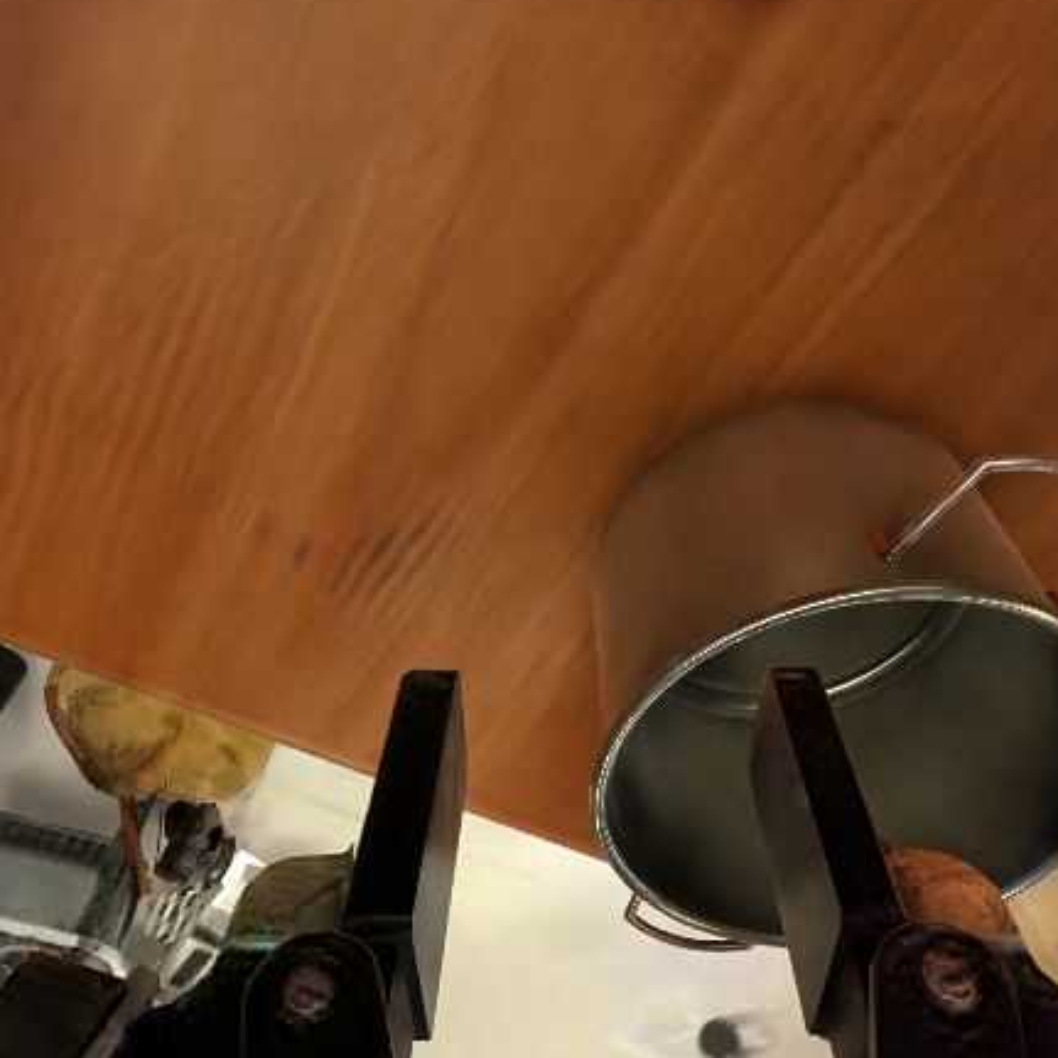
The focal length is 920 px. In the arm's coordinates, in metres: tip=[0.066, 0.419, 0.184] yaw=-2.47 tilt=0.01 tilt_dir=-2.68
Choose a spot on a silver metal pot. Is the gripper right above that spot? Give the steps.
Silver metal pot: at (862, 501)
Where the gripper would land: (591, 410)
Offset right in the image ≈ 0.046 m
Offset up in the image ≈ 0.003 m
Image right, in the arm's axes = (cos(yaw), sin(yaw)) = (cos(-2.47), sin(-2.47)) = (-0.783, -0.622)
Image up, in the arm's axes = (-sin(yaw), cos(yaw)) = (0.622, -0.783)
Move = offset right × image right + offset up × image up = 0.046 × (-0.783, -0.622) + 0.003 × (0.622, -0.783) = (-0.034, -0.031) m
Target = tip + move = (0.066, 0.419) + (-0.034, -0.031) = (0.032, 0.388) m
Length of the move = √((-0.034)² + (-0.031)²) = 0.046 m
Lined up (within 0.02 m)? 0.046 ≥ 0.02, so no
